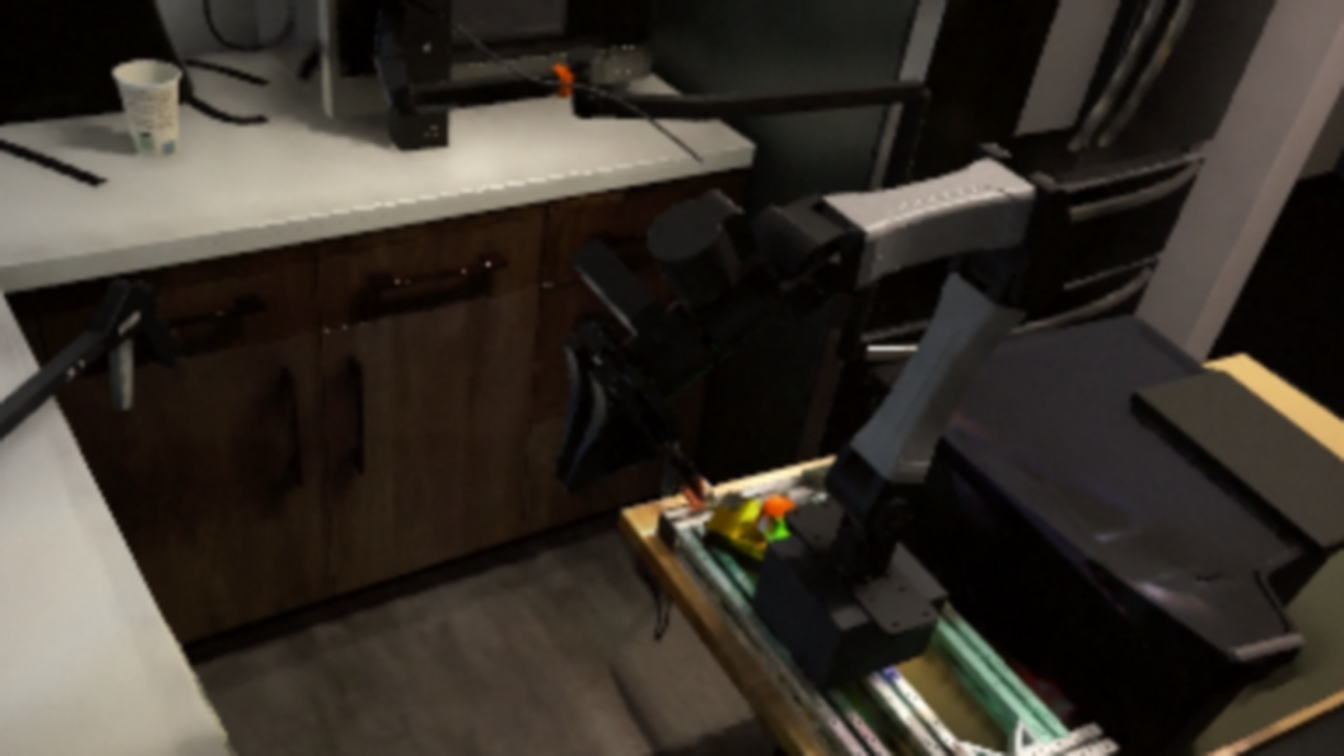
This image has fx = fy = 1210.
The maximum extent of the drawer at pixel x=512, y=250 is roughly 38 centimetres.
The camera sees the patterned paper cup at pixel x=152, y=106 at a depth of 169 centimetres.
